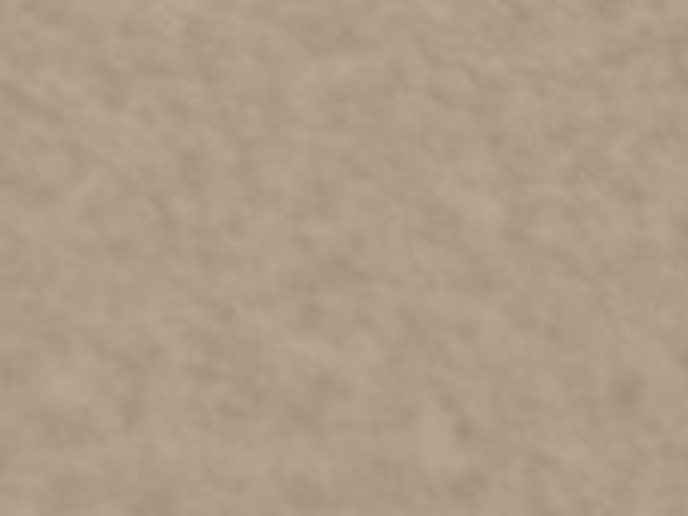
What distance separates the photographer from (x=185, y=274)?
0.870 feet

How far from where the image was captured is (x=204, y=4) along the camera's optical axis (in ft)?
0.93

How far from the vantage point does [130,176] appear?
0.27m

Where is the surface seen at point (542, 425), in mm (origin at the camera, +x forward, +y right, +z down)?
(269, 14, 12)

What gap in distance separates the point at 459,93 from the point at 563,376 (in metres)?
0.03

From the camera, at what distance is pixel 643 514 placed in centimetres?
26.7

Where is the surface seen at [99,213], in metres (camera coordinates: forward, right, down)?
(0.266, -0.017, -0.003)

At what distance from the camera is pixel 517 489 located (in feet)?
0.87

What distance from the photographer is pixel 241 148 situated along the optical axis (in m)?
0.27

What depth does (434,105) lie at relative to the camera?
28.5 cm

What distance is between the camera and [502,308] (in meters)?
0.27

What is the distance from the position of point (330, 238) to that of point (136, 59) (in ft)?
0.07

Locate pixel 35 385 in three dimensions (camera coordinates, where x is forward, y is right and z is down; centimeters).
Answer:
(25.4, -2.1, 0.9)

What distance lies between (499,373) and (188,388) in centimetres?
2.5

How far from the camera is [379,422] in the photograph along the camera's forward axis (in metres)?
0.26
